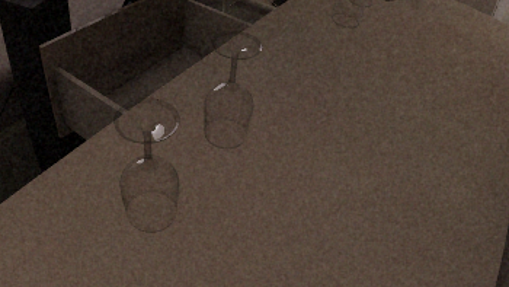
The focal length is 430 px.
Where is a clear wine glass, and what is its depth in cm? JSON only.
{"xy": [218, 115], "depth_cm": 46.9}
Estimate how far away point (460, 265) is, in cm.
38.2
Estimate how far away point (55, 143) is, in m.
1.047
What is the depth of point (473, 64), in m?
0.691
